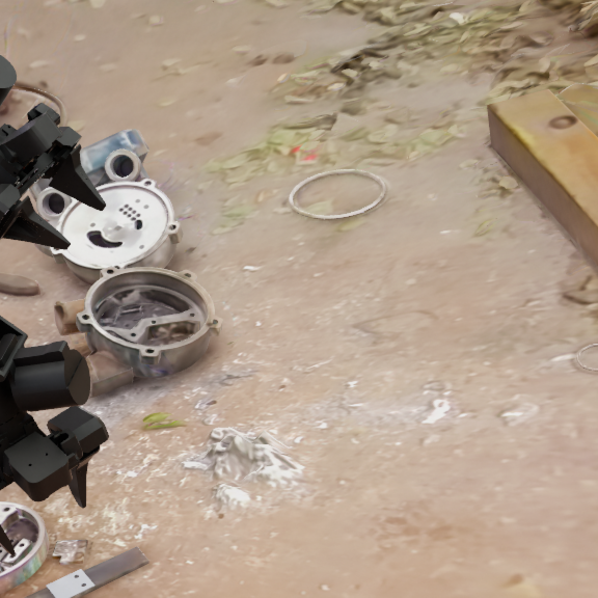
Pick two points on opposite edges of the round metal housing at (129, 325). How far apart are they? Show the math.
Actual size ~ 17.1 cm
Opposite edges: (88, 346), (204, 289)
Apparent size = sqrt((204 - 88)**2 + (346 - 289)**2) = 129 px
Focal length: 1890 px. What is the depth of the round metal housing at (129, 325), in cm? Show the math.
Distance = focal length * actual size / apparent size = 1890 * 17.1 / 129 = 250.5 cm
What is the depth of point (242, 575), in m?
2.06
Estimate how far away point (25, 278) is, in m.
2.63
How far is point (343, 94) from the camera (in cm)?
306.0
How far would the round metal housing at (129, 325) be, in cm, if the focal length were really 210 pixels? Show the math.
Distance = focal length * actual size / apparent size = 210 * 17.1 / 129 = 27.8 cm
